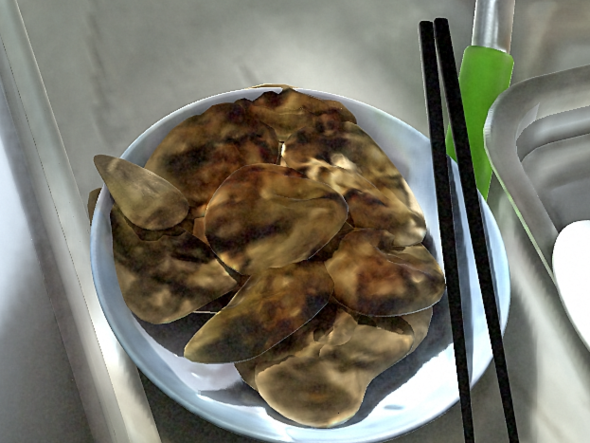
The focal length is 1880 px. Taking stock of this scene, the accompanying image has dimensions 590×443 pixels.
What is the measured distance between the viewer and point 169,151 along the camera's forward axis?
0.805 meters

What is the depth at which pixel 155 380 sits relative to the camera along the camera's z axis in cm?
73.9

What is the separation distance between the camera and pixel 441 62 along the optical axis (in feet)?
2.791

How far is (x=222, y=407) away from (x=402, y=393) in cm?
7.9

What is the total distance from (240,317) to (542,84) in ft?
0.644

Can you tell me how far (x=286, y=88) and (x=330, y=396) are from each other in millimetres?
150

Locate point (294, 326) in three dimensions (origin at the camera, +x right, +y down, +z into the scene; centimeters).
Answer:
(0.0, 4.3, 76.3)

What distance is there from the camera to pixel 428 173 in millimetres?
830

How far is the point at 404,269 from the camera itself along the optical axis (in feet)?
2.562

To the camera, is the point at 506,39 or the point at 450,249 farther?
the point at 506,39

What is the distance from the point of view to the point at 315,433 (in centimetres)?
74.6

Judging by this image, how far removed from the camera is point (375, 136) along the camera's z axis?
836mm

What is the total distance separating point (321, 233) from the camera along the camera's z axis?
0.776m

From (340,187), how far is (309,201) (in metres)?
0.022

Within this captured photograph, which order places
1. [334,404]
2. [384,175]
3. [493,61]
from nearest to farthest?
[334,404] → [384,175] → [493,61]

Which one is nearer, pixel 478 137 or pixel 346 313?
pixel 346 313

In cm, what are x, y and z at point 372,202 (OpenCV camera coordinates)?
(3.3, -0.8, 80.4)
